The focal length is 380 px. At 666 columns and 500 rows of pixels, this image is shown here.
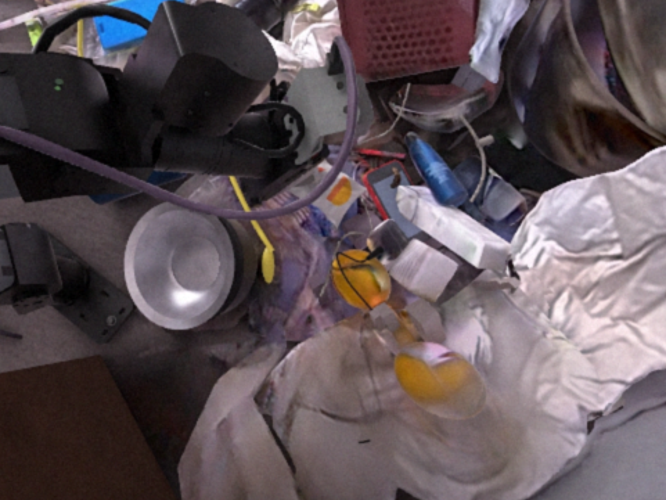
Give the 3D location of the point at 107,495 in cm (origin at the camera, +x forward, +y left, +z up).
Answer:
(36.5, 22.5, -24.3)

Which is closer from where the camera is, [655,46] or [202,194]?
[655,46]

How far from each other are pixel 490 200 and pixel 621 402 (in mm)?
259

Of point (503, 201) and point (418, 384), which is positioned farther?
point (503, 201)

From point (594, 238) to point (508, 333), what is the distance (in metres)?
0.140

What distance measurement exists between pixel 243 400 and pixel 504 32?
0.477 m

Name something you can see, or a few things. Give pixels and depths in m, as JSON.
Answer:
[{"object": "blue bottle", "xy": [435, 182], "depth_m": 0.476}]

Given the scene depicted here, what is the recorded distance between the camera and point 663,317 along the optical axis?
38.9cm

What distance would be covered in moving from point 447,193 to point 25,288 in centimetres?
47.5

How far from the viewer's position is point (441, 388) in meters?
0.364

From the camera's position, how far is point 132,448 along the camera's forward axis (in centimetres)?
44.3

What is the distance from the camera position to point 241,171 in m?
0.317

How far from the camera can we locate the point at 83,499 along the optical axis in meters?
0.336

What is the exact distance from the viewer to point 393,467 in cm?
42.5

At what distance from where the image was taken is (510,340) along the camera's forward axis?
1.526 ft

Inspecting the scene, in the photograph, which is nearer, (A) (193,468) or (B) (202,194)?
(A) (193,468)

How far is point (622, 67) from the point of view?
0.363 metres

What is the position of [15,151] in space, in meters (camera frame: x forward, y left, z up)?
(0.186, 0.166, 0.051)
